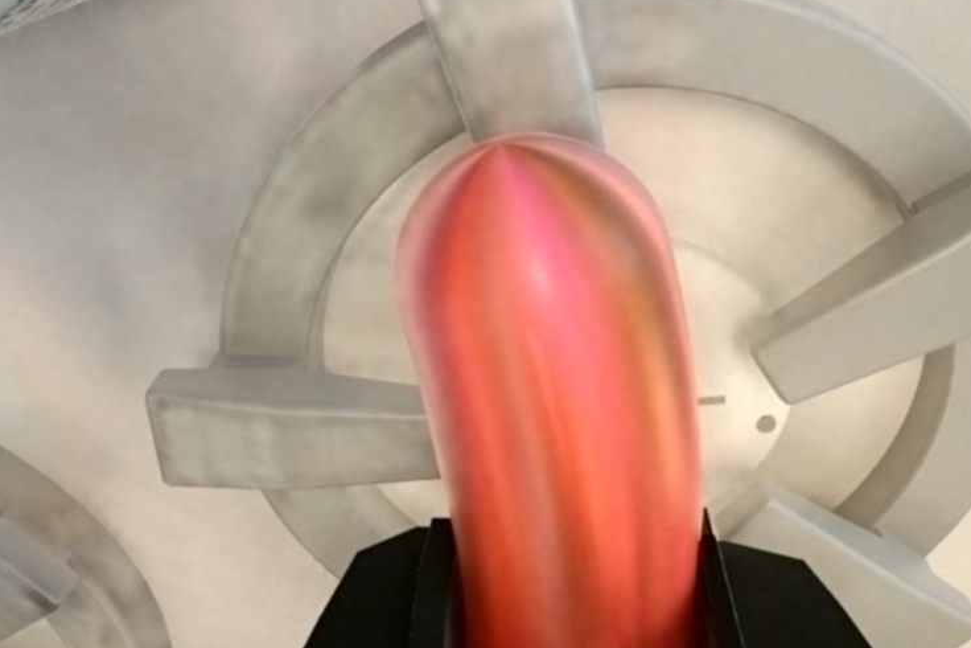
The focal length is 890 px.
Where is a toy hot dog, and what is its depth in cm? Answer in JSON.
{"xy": [547, 402], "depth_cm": 7.2}
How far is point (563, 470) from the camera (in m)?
0.076
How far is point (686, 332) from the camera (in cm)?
8.1
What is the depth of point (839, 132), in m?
0.121
